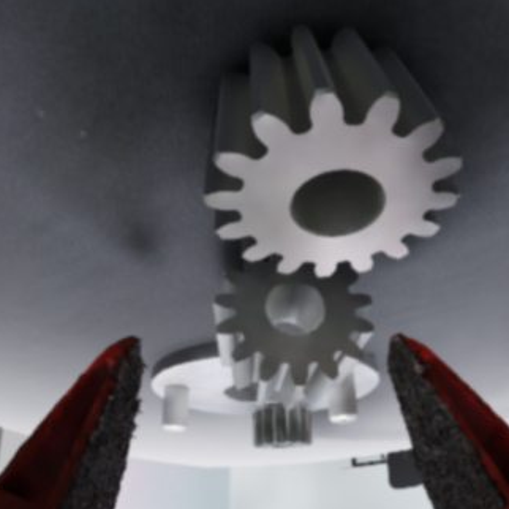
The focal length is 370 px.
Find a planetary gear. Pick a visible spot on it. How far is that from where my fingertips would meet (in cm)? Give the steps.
Where the fingertips would meet: pixel (269, 369), depth ≈ 10.0 cm
Planetary gear: pixel (291, 353), depth ≈ 8.8 cm
Forward = object depth − fingertip depth = 8.8 − 10.0 = -1.2 cm
Right of the fingertips ≈ 0.5 cm
Down from the fingertips ≈ -0.7 cm
Distance = √(forward² + right² + down²) = √((-1.2)² + 0.5² + (-0.7)²) = 1.5 cm
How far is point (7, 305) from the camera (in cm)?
14.1
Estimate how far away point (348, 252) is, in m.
0.067
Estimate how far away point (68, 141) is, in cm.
7.3
